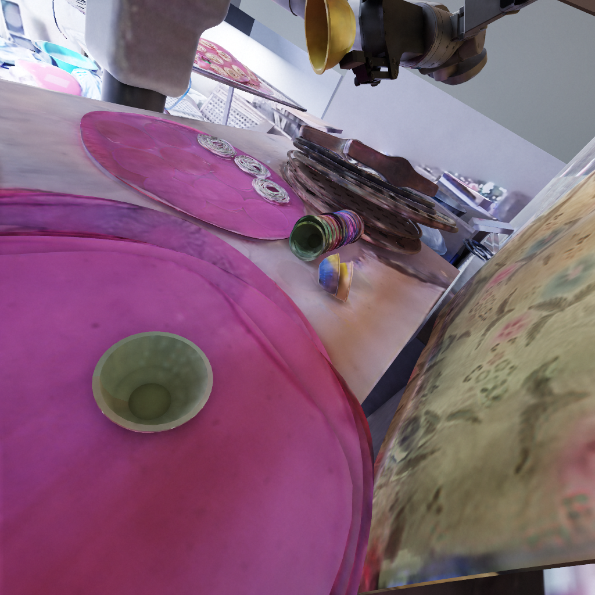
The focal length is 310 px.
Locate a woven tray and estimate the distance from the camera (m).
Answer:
(375, 193), 0.556 m

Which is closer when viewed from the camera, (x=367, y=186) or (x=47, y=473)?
(x=47, y=473)

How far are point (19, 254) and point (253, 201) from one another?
1.152 feet

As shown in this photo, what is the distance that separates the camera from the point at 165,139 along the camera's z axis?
1.758ft

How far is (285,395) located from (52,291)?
0.179 m

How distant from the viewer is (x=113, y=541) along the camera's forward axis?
13.9 centimetres

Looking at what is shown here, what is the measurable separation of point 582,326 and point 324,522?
0.254m

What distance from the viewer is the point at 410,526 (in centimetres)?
25.8

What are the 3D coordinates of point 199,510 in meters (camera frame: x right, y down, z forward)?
(-0.052, 0.112, 0.161)

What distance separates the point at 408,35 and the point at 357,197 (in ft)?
1.392

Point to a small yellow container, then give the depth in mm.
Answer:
(332, 27), 242 mm

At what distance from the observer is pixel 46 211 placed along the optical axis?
0.289 meters

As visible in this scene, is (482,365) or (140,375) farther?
(482,365)

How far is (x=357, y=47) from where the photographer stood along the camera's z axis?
23.25 inches

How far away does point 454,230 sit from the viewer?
0.628 m

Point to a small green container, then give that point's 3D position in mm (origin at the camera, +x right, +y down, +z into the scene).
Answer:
(142, 368), at (-96, 44, 190)

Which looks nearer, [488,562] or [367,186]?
[488,562]

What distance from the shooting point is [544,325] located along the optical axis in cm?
30.2

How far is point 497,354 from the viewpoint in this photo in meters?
0.336

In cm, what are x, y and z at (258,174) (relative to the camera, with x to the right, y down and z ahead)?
(-7.7, -24.0, 59.7)

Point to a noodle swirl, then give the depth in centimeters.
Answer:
(247, 165), 60.5 centimeters
